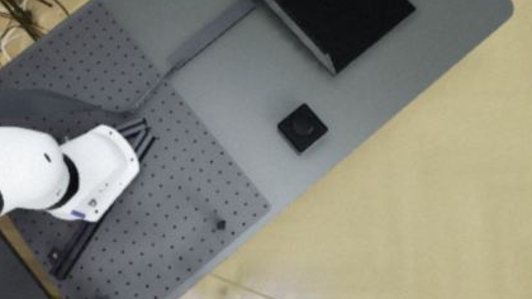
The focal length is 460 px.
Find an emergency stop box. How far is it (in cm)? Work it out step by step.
Pixel: (309, 129)
Edges: (286, 143), (317, 116)
Span in pixels = √((317 − 286)² + (143 − 116)²) = 41 px
Physical span ≈ 8.7 cm
Depth = focal length × physical span ÷ span in pixels = 460 × 8.7 ÷ 41 = 97.6 cm
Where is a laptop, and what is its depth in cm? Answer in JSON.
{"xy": [319, 13], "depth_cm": 106.0}
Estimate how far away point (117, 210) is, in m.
1.003
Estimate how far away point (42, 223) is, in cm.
101.0
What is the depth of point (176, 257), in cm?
97.1
